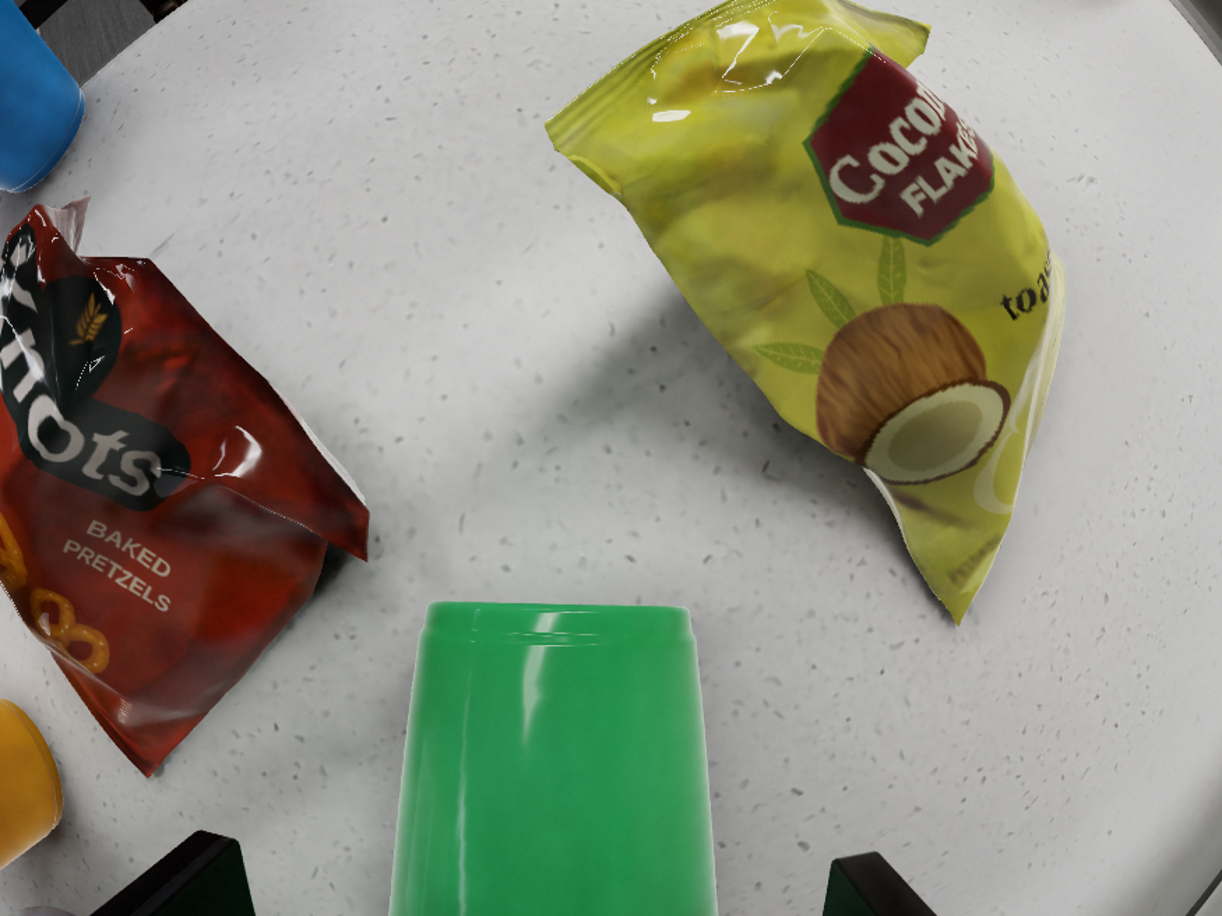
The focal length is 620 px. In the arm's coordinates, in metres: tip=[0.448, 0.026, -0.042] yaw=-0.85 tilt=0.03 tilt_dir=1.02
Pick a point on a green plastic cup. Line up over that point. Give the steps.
Green plastic cup: at (581, 719)
Going straight down, the gripper lands at: (537, 864)
Gap right in the image ≈ 0.008 m
Gap up in the image ≈ 0.025 m
Image right, in the arm's axes = (cos(yaw), sin(yaw)) = (cos(-0.85), sin(-0.85)) = (0.660, -0.751)
Image up, in the arm's axes = (-sin(yaw), cos(yaw)) = (0.751, 0.660)
Move = gap right × image right + gap up × image up = 0.008 × (0.660, -0.751) + 0.025 × (0.751, 0.660) = (0.024, 0.010) m
New position = tip + move = (0.448, 0.026) + (0.024, 0.010) = (0.472, 0.036) m
Length of the move = √(0.024² + 0.010²) = 0.026 m
Already lined up (within 0.02 m)? 0.026 ≥ 0.02, so no
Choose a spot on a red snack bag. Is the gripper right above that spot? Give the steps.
Red snack bag: at (138, 508)
Going straight down, the gripper lands at: (537, 864)
Gap right in the image ≈ -0.095 m
Gap up in the image ≈ 0.058 m
Image right, in the arm's axes = (cos(yaw), sin(yaw)) = (cos(-0.85), sin(-0.85)) = (0.660, -0.751)
Image up, in the arm's axes = (-sin(yaw), cos(yaw)) = (0.751, 0.660)
Move = gap right × image right + gap up × image up = -0.095 × (0.660, -0.751) + 0.058 × (0.751, 0.660) = (-0.019, 0.110) m
New position = tip + move = (0.448, 0.026) + (-0.019, 0.110) = (0.429, 0.136) m
Length of the move = √((-0.019)² + 0.110²) = 0.112 m
Lined up (within 0.02 m)? 0.112 ≥ 0.02, so no
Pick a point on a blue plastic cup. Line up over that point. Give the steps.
Blue plastic cup: at (13, 131)
Going straight down, the gripper lands at: (537, 864)
Gap right in the image ≈ -0.213 m
Gap up in the image ≈ 0.197 m
Image right, in the arm's axes = (cos(yaw), sin(yaw)) = (cos(-0.85), sin(-0.85)) = (0.660, -0.751)
Image up, in the arm's axes = (-sin(yaw), cos(yaw)) = (0.751, 0.660)
Move = gap right × image right + gap up × image up = -0.213 × (0.660, -0.751) + 0.197 × (0.751, 0.660) = (0.007, 0.290) m
New position = tip + move = (0.448, 0.026) + (0.007, 0.290) = (0.455, 0.316) m
Length of the move = √(0.007² + 0.290²) = 0.290 m
Already lined up (within 0.02 m)? 0.290 ≥ 0.02, so no
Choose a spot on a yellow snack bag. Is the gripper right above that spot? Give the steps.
Yellow snack bag: at (814, 169)
Going straight down, the gripper lands at: (537, 864)
Gap right in the image ≈ 0.053 m
Gap up in the image ≈ 0.125 m
Image right, in the arm's axes = (cos(yaw), sin(yaw)) = (cos(-0.85), sin(-0.85)) = (0.660, -0.751)
Image up, in the arm's axes = (-sin(yaw), cos(yaw)) = (0.751, 0.660)
Move = gap right × image right + gap up × image up = 0.053 × (0.660, -0.751) + 0.125 × (0.751, 0.660) = (0.129, 0.043) m
New position = tip + move = (0.448, 0.026) + (0.129, 0.043) = (0.577, 0.069) m
Length of the move = √(0.129² + 0.043²) = 0.136 m
Lined up (within 0.02 m)? 0.136 ≥ 0.02, so no
